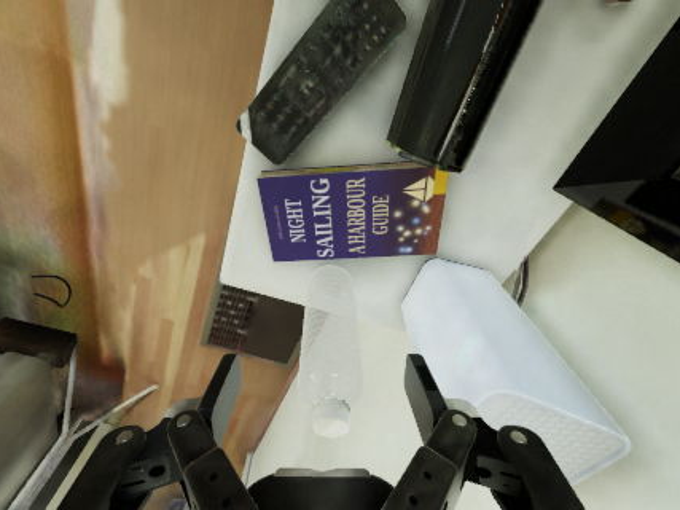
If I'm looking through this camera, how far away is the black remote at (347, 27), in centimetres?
I'd say 23.3 centimetres.
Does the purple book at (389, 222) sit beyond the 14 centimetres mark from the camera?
Yes.
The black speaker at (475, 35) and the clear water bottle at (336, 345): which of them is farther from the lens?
The clear water bottle is farther.
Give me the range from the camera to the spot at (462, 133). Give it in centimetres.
Its depth is about 22.2 centimetres.
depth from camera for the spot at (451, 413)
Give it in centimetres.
I'd estimate 11.4 centimetres.
